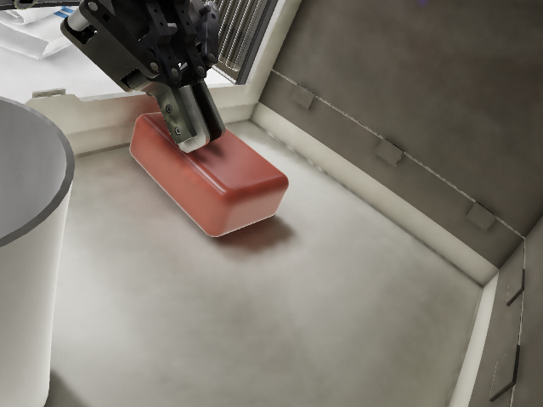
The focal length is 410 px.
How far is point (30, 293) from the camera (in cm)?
7.5
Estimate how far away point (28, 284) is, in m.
0.07
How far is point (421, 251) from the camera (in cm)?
32.7
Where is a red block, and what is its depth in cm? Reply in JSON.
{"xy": [193, 180], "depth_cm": 23.2}
